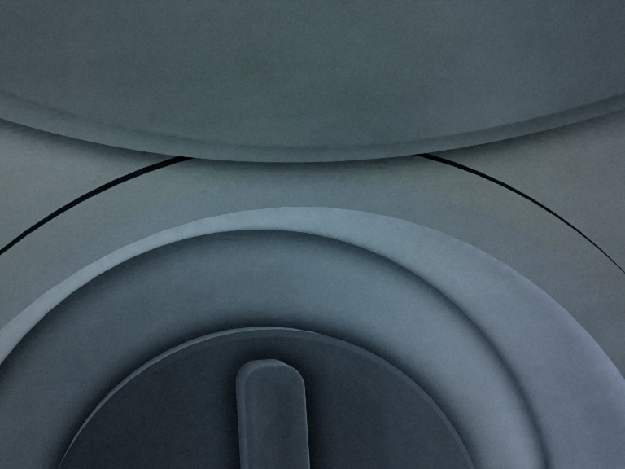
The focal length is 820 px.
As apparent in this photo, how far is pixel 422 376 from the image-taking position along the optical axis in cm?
13.2

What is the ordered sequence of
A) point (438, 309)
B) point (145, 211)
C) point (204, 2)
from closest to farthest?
point (204, 2), point (145, 211), point (438, 309)

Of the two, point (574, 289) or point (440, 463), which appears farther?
point (440, 463)

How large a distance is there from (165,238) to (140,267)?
1.7 cm

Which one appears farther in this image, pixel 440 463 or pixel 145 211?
pixel 440 463

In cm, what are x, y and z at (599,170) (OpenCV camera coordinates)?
(3.5, -0.8, 10.2)

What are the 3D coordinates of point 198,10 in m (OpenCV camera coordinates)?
(-0.009, -0.017, 0.063)

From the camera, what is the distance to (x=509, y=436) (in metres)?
0.134

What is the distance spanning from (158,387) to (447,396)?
48 millimetres

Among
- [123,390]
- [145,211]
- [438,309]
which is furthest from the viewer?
[438,309]

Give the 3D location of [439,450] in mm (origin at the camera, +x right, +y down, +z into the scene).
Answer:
(19, 32, 121)

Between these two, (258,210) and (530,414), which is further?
(530,414)

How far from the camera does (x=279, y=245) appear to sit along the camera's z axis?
129mm

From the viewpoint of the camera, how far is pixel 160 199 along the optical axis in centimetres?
8.9

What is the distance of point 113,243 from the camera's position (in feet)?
0.289

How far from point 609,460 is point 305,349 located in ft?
0.147

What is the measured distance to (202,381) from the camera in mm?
115

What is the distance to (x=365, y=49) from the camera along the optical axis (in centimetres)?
6.9

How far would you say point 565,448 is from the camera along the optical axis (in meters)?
0.128

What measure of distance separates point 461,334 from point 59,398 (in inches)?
2.51

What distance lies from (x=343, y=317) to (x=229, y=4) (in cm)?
7.5

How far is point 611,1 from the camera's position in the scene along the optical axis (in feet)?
0.220
